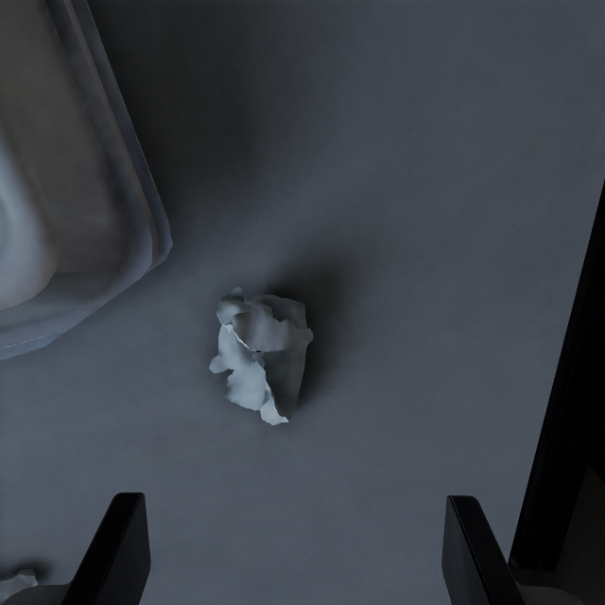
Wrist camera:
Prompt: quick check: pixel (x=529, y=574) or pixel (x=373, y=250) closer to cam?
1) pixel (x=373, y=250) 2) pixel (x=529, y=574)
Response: 1)

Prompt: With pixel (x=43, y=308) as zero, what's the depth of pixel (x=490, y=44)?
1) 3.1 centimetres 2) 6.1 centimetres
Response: 1)

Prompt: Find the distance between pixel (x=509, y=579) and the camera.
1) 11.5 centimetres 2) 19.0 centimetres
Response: 1)

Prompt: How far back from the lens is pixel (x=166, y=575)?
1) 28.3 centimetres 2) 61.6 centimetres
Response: 1)

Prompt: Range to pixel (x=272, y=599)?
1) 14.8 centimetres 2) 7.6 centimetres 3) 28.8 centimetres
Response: 3)

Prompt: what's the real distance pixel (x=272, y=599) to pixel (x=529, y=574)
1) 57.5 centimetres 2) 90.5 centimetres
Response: 2)

